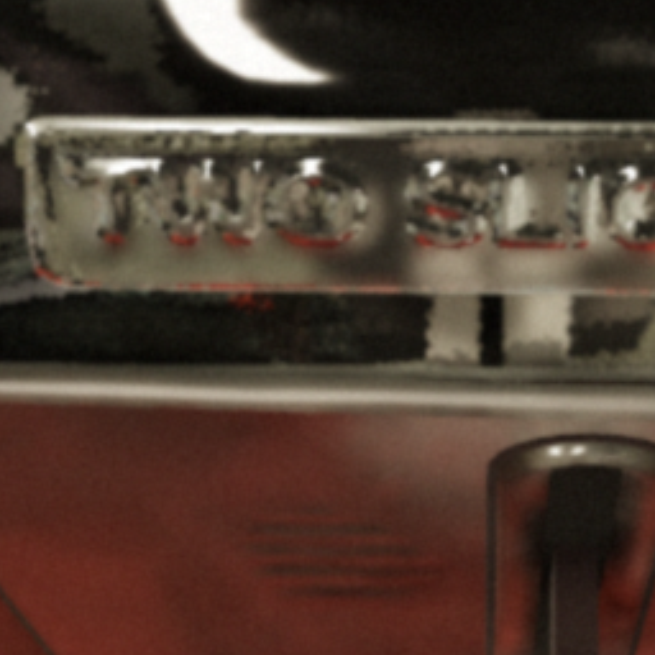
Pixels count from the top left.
> Distance of the surface at <466, 423> from the lens?
10 centimeters
> Find the depth of the surface at <6, 477>.
11 centimeters
> How far do you reckon the surface at <269, 592> is from the surface at <29, 438>?
3 centimeters
